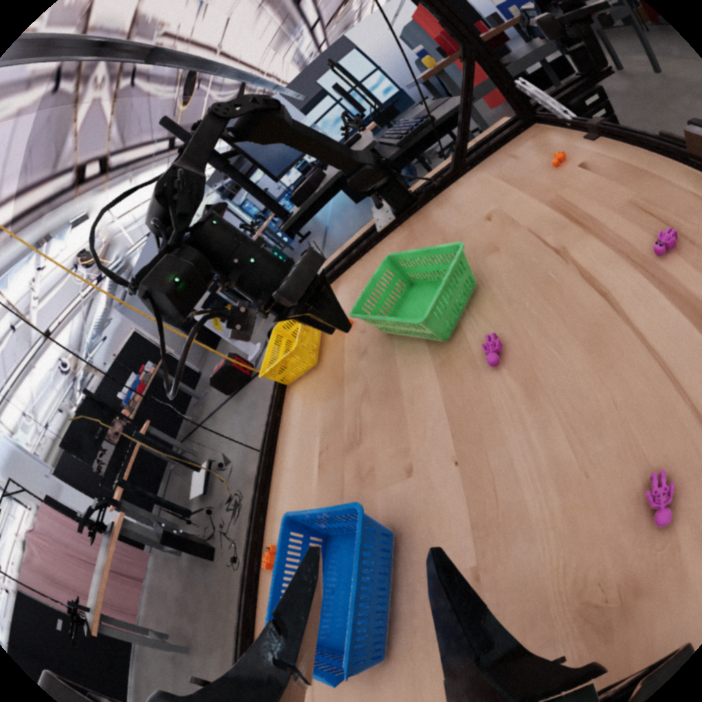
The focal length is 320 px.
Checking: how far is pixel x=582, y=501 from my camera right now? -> 0.156 m.
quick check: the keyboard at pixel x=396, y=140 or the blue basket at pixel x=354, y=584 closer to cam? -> The blue basket.
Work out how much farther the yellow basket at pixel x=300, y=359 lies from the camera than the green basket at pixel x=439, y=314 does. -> 0.214 m.
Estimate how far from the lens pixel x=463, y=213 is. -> 0.479 m.
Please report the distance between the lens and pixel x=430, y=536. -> 0.227 m.
